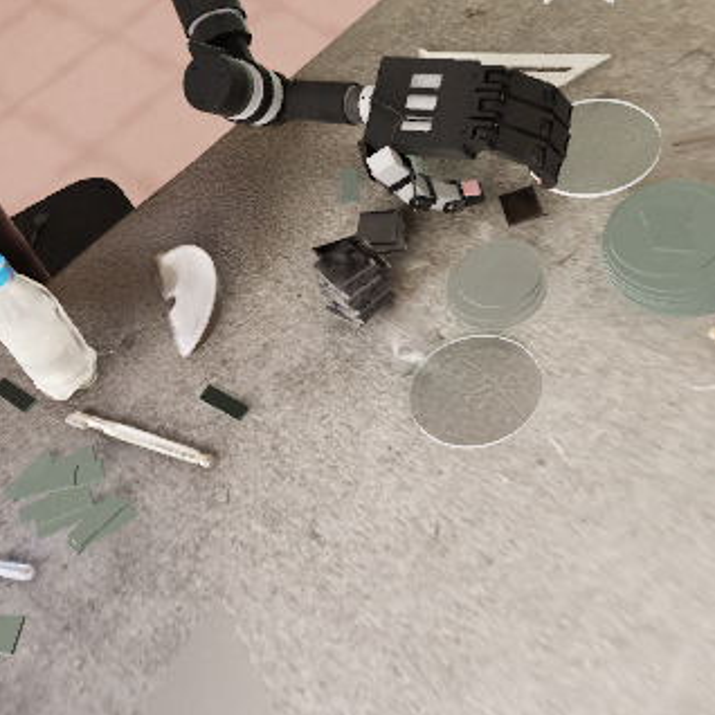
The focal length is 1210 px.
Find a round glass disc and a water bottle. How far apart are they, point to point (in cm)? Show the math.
Round glass disc: pixel (457, 399), depth: about 131.0 cm
Water bottle: pixel (28, 315), depth: about 128.7 cm
Gap across the image: about 46.4 cm
Depth gap = 131.0 - 128.7 = 2.3 cm
Total distance = sqrt(gap across the image^2 + depth gap^2) = sqrt(46.4^2 + 2.3^2) = 46.5 cm
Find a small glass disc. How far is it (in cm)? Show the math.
Location: (513, 277)
Opposite edges: (456, 274), (541, 274)
Apparent size = 541 - 456 = 85 px
True size: about 9.9 cm
Depth = focal length * true size / apparent size = 1210 * 9.9 / 85 = 140.9 cm
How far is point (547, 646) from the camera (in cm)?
112.5
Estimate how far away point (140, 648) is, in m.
1.188
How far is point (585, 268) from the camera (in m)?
1.399
